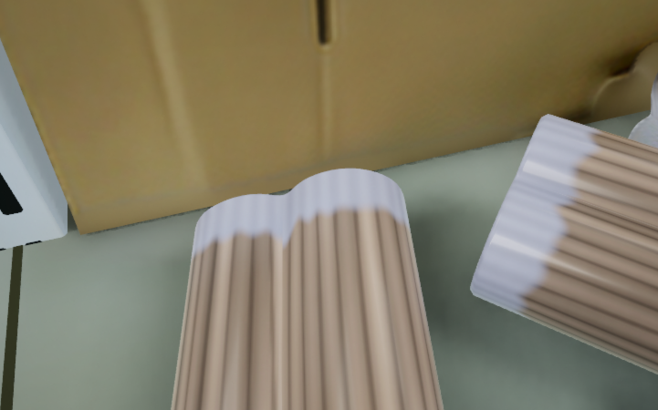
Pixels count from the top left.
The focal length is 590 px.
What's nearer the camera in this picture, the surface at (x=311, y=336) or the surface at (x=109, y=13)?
surface at (x=311, y=336)
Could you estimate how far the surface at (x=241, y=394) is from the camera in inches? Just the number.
4.1
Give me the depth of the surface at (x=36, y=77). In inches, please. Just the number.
5.7
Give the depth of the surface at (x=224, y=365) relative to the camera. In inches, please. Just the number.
4.3
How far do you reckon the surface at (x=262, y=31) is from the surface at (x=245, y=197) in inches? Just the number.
1.8
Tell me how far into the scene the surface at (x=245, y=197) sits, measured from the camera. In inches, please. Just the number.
5.4
